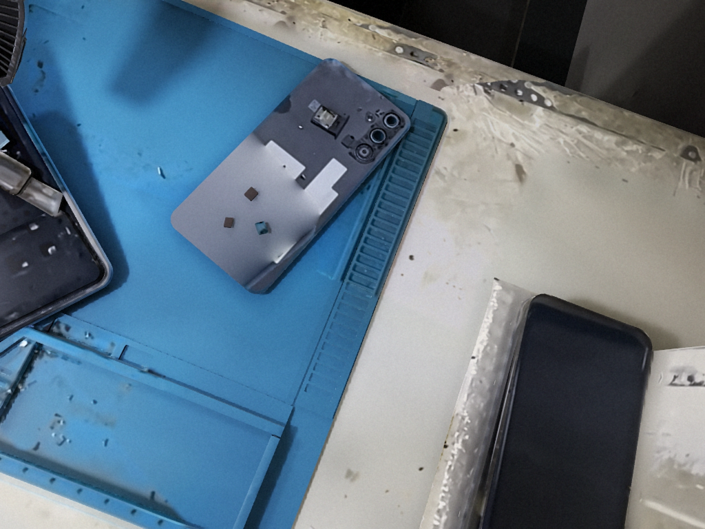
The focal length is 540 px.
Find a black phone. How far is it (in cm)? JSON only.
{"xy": [581, 381], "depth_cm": 29.8}
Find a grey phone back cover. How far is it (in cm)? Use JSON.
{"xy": [300, 193], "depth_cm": 32.9}
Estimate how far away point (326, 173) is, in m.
0.33
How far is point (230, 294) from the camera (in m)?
0.31
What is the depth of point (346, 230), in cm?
33.0
